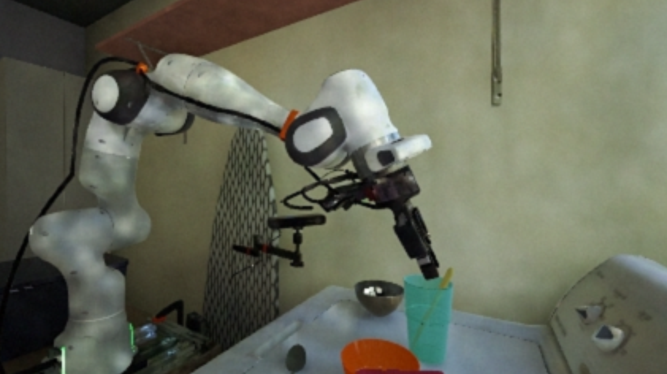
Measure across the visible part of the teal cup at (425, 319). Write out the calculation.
True span: about 7.4 cm
Edge pixels: (407, 319), (451, 319)
Apparent span = 451 - 407 = 44 px
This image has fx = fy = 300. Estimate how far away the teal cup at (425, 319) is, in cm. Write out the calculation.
Distance = focal length * true span / apparent span = 300 * 7.4 / 44 = 50.5 cm
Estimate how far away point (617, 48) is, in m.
0.65
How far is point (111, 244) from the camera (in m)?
0.70
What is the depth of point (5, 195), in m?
1.41
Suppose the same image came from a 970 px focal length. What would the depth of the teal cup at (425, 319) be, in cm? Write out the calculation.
Distance = focal length * true span / apparent span = 970 * 7.4 / 44 = 163.1 cm
